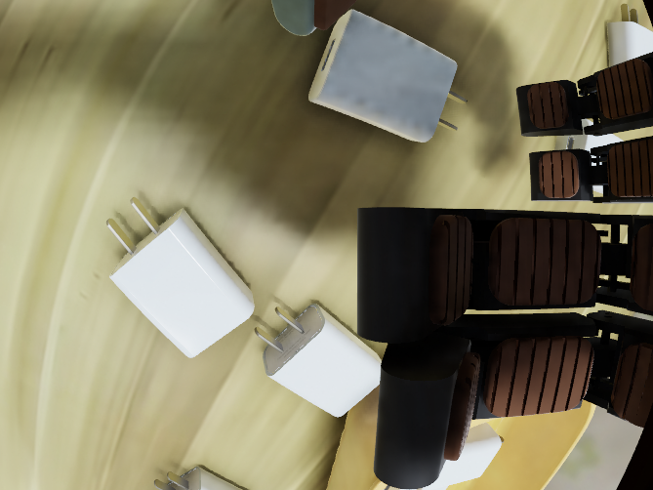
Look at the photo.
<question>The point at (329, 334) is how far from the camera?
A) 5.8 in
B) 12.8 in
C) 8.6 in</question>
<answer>A</answer>
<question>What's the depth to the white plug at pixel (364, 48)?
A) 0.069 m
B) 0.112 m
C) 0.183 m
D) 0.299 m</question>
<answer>B</answer>
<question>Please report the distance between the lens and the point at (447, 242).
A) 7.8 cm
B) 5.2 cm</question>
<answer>B</answer>
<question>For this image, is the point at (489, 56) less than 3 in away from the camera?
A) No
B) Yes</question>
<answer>A</answer>
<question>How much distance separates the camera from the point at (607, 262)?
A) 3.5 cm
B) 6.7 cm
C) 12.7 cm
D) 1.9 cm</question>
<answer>B</answer>
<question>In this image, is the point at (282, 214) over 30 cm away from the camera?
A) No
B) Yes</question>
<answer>A</answer>
